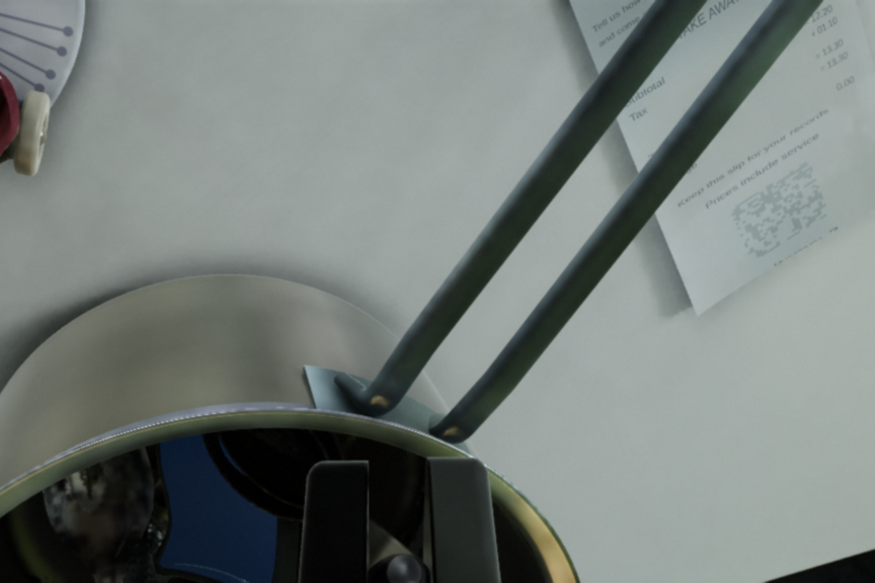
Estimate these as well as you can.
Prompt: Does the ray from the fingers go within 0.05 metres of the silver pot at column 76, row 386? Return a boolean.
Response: False

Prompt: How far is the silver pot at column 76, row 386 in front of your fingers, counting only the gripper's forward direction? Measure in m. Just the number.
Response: 0.091

